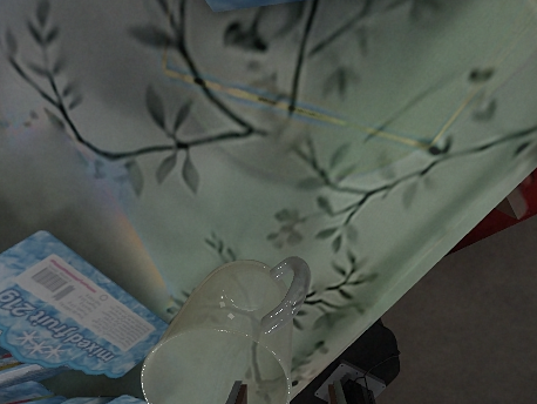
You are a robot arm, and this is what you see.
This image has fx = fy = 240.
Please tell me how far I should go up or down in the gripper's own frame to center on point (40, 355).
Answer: Down 2.0cm.
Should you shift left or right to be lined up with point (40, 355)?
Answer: Left.
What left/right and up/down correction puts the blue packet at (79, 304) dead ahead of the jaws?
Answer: Left 17.5cm / up 1.9cm.
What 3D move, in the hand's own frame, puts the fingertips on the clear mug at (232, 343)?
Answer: Left 5.2cm / down 1.9cm / forward 7.9cm.
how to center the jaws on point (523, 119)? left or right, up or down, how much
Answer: Right 18.3cm / up 16.9cm.
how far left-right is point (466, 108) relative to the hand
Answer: Right 13.6cm.
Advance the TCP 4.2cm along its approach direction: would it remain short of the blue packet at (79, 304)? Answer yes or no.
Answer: Yes.
